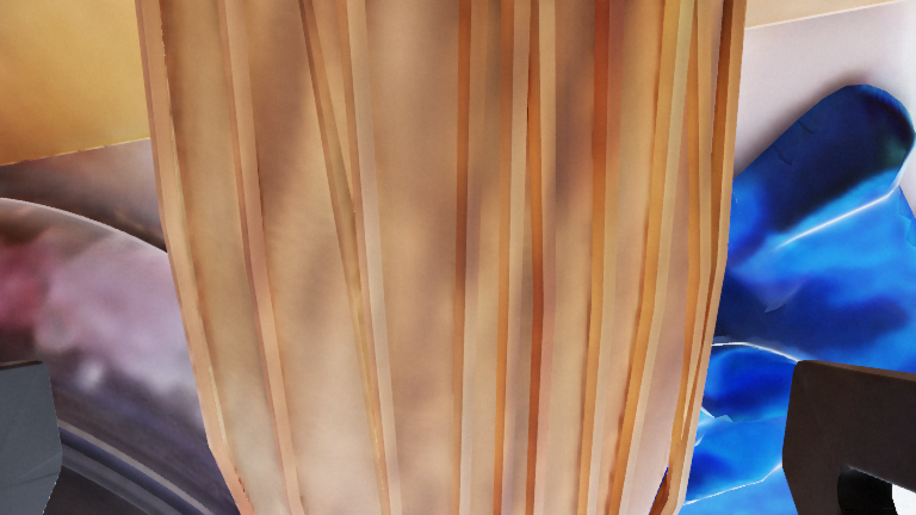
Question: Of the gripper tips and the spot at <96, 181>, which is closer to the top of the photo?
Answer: the spot at <96, 181>

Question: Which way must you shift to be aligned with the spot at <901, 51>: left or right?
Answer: right

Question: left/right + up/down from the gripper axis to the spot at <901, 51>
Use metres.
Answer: right 0.130 m / up 0.026 m

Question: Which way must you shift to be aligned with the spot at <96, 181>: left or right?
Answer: left

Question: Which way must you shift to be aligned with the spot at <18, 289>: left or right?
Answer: left

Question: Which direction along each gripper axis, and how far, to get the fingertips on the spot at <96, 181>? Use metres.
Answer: left 0.128 m / down 0.026 m / forward 0.218 m

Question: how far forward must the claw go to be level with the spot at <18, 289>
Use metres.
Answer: around 0.146 m

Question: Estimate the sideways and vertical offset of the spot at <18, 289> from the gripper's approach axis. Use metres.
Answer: left 0.125 m / down 0.041 m

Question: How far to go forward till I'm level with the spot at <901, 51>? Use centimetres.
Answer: around 16.1 cm

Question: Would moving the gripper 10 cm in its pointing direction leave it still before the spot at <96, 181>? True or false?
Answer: true

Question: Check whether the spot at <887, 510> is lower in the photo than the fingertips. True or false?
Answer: true

